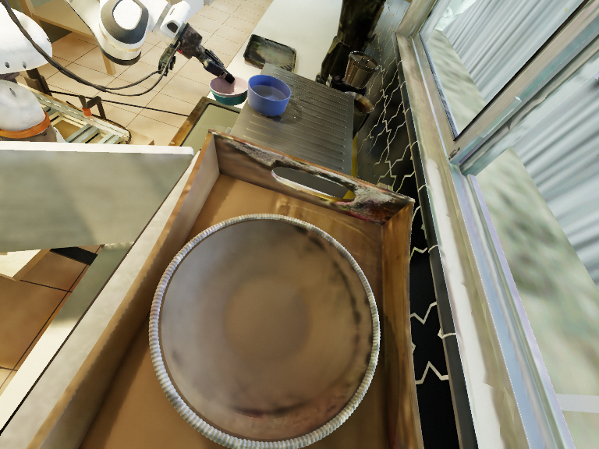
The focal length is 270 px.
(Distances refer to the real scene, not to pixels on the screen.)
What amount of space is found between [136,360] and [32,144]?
35.7cm

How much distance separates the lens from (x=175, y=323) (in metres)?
0.273

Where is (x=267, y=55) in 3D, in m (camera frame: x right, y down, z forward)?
(-0.166, -0.864, 1.373)

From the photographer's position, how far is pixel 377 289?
0.416 metres

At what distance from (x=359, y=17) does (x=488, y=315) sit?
3.851 feet

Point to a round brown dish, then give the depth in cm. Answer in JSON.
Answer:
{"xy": [231, 318], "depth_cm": 32.1}

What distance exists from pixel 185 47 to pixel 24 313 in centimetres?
143.2

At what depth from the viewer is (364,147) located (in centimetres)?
105.9

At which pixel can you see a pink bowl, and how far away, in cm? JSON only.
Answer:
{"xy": [226, 88], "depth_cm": 85.3}

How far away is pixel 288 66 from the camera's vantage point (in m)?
1.373

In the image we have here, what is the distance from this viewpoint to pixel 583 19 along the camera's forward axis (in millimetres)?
410

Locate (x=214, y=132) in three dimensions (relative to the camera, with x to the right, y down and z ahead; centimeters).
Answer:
(-13.2, -14.2, 41.5)

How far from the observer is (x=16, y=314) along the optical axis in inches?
49.22

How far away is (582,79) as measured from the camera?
447 millimetres

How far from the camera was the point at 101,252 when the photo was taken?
0.625m

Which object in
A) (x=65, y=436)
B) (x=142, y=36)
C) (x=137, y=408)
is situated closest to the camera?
(x=65, y=436)

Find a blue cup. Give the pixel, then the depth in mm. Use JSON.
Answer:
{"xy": [273, 97], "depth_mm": 683}

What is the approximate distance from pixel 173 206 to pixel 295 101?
500mm

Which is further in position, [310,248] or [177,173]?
[177,173]

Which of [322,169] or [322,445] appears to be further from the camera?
[322,169]
